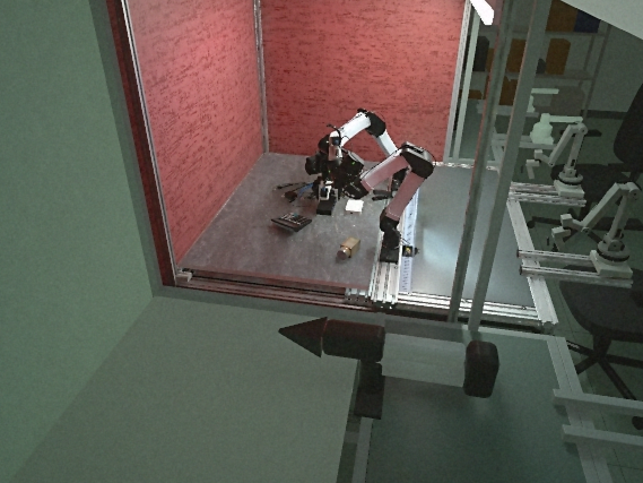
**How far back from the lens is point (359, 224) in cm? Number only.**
206

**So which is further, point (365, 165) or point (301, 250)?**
point (365, 165)

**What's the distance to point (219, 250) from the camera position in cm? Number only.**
189

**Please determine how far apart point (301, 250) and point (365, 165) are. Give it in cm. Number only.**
88

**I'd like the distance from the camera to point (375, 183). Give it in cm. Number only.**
173

